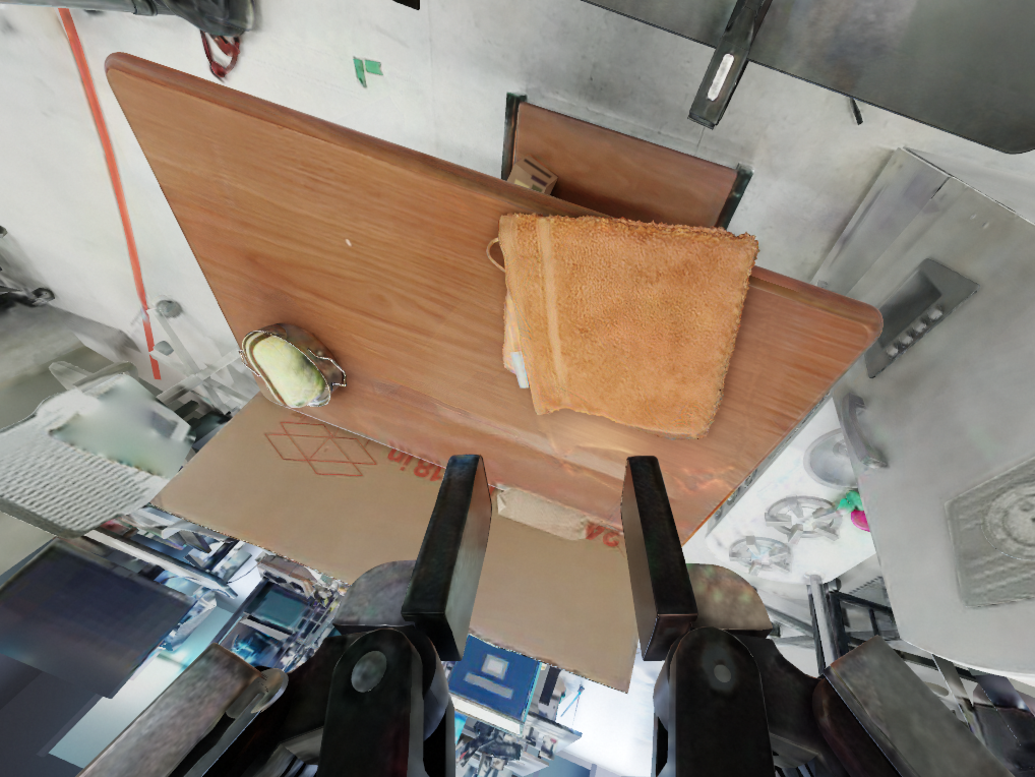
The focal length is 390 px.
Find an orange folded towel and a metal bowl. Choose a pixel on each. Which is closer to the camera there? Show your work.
Orange folded towel: at (601, 342), depth ≈ 31.6 cm
Metal bowl: at (328, 373), depth ≈ 42.8 cm
Compare the depths: 31.6 < 42.8
Closer: orange folded towel
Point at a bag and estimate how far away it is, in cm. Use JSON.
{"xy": [208, 2], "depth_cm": 80.2}
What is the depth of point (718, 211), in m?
0.837
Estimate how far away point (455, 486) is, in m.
0.081
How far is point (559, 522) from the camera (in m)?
0.503
